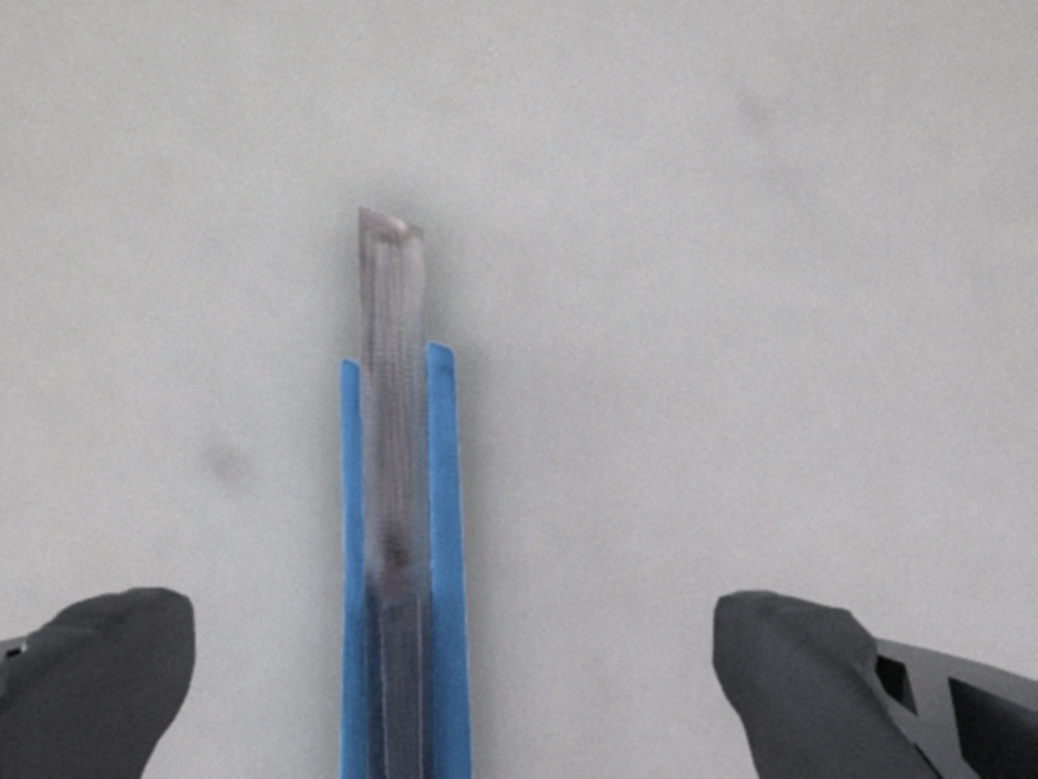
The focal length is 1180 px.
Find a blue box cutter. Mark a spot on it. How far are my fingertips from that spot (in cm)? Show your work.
Where the fingertips would meet: at (431, 675), depth: about 11.6 cm
Blue box cutter: at (418, 526), depth: about 17.7 cm
Ahead = object depth - fingertip depth = 17.7 - 11.6 = 6.1 cm
Right of the fingertips: about -0.3 cm
Down from the fingertips: about -0.5 cm
Straight-line distance = sqrt(ahead^2 + right^2 + down^2) = sqrt(6.1^2 + (-0.3)^2 + (-0.5)^2) = 6.1 cm
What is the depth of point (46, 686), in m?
0.084
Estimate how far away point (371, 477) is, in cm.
17.7
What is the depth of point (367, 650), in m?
0.177
